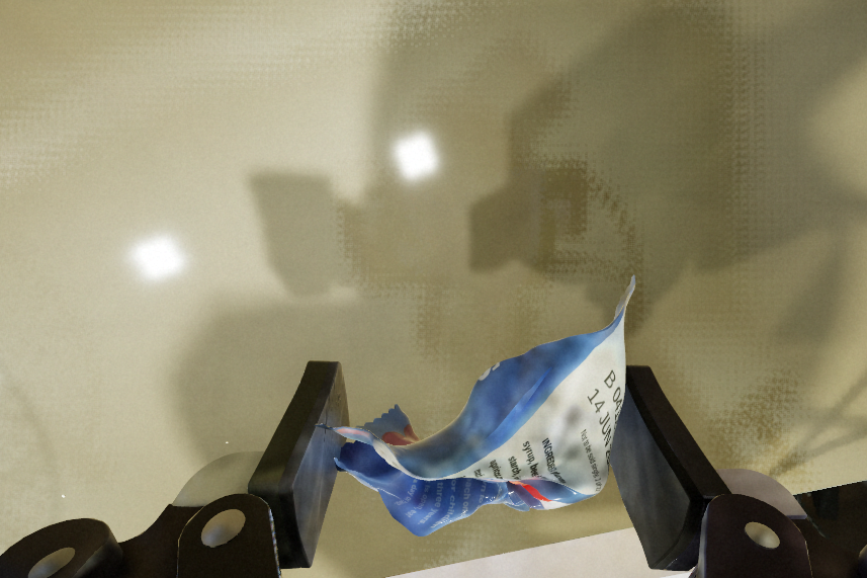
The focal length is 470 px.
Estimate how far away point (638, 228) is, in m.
0.141
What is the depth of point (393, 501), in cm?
9.7
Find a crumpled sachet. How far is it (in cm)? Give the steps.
Position in the image: (557, 450)
Opposite edges: (484, 371), (548, 509)
Size in the image = √((548 - 484)² + (509 - 371)²) = 152 px
Actual size ≈ 2.8 cm
Depth = focal length × actual size / size in the image = 470 × 2.8 / 152 = 8.7 cm
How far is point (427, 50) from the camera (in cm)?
11.8
